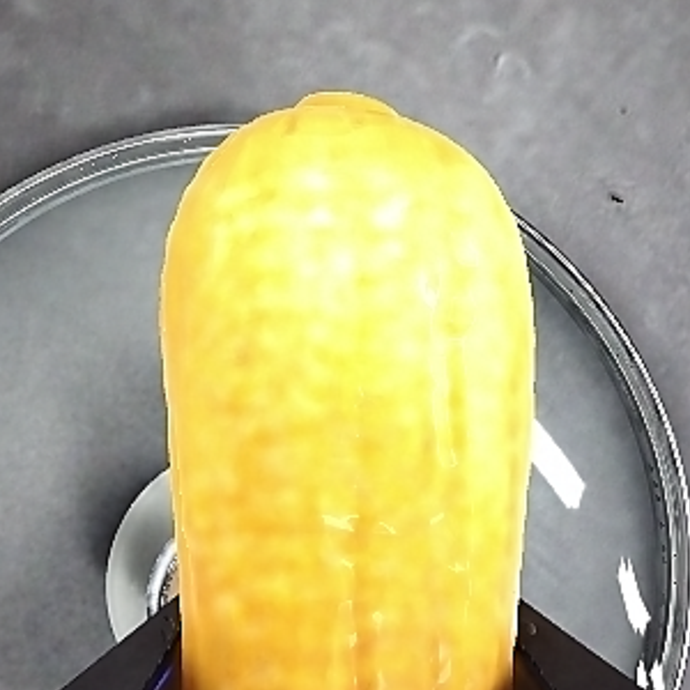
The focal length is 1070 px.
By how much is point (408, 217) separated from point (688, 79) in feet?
0.735

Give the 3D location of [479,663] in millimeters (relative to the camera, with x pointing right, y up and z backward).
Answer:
(13, -31, -104)

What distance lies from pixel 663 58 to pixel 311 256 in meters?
0.229

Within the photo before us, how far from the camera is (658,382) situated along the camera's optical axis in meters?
0.297

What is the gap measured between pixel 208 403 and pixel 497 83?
215 mm

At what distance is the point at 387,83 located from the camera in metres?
0.295

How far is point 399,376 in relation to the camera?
0.102m

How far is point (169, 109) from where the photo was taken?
0.953 ft

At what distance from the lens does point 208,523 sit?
0.104 meters

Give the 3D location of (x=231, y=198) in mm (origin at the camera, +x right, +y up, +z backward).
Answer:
(-11, 14, -106)

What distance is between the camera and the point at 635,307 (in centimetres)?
29.7

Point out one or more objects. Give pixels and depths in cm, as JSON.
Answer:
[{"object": "yellow corn", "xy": [316, 228], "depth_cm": 10.3}]

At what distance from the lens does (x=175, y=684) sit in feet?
0.363

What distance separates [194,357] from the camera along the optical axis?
10.5cm

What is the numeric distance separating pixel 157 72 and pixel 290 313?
0.677ft
